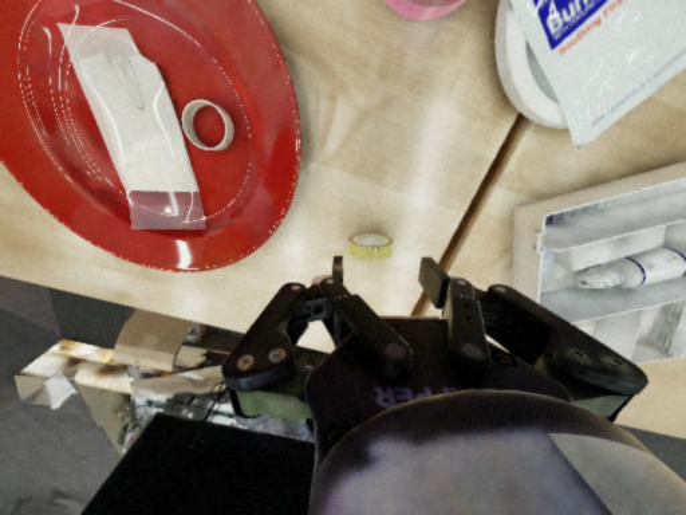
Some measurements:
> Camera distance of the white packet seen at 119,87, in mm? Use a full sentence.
The white packet seen at 119,87 sits 170mm from the camera.
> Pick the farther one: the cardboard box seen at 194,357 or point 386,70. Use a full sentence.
Given the cardboard box seen at 194,357 and point 386,70, the farther one from the lens is the cardboard box seen at 194,357.
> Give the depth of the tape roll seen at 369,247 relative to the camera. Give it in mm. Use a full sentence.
The z-distance from the camera to the tape roll seen at 369,247 is 195mm.
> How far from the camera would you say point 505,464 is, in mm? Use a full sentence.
The depth at point 505,464 is 29mm.
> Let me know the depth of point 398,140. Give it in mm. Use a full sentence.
Judging by eye, point 398,140 is 201mm from the camera.
